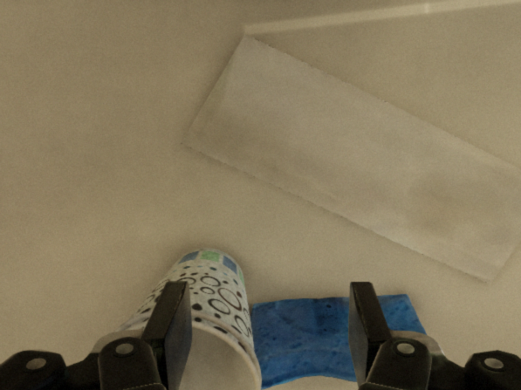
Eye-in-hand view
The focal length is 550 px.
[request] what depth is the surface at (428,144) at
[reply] The camera sees the surface at (428,144) at a depth of 0.361 metres.
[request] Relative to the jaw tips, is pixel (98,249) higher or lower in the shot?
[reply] In the shot, pixel (98,249) appears higher than the jaw tips.
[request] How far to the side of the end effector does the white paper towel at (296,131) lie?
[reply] Measured left/right from the fingertips, the white paper towel sits 0.014 metres to the right.
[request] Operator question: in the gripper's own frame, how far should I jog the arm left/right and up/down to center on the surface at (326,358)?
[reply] To line the gripper up with the surface at (326,358) in its own frame, it should move 0.033 metres to the right and 0.107 metres down.
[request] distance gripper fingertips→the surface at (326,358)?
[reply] The distance separating the surface at (326,358) from the fingertips is 0.179 metres.
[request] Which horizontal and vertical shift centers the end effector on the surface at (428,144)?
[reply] Lining the jaws up with the surface at (428,144) requires a translation of 0.102 metres to the right and 0.016 metres up.
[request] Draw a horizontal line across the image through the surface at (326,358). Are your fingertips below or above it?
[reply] The fingertips appear above the surface at (326,358) in the image.
